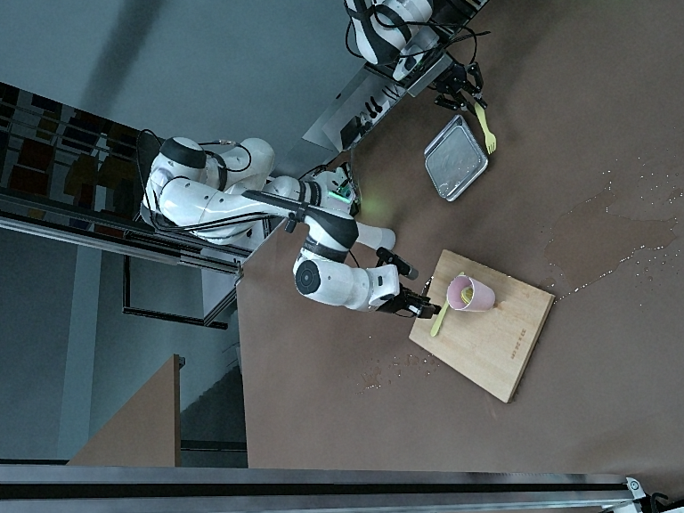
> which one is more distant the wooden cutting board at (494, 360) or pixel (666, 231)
the wooden cutting board at (494, 360)
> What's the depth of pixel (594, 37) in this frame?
approx. 1.22 m
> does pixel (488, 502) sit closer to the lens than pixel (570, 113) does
yes
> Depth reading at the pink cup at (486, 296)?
approx. 1.23 m
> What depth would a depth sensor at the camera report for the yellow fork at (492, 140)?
approx. 1.31 m
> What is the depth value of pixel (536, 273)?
approx. 1.20 m
